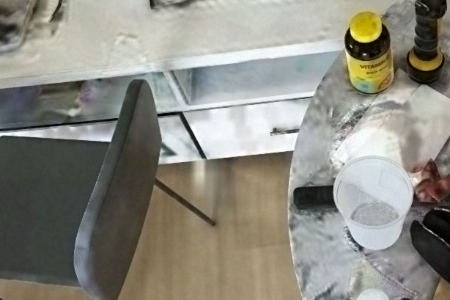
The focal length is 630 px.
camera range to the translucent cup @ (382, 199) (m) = 1.0
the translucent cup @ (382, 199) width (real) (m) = 0.1
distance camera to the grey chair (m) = 1.4
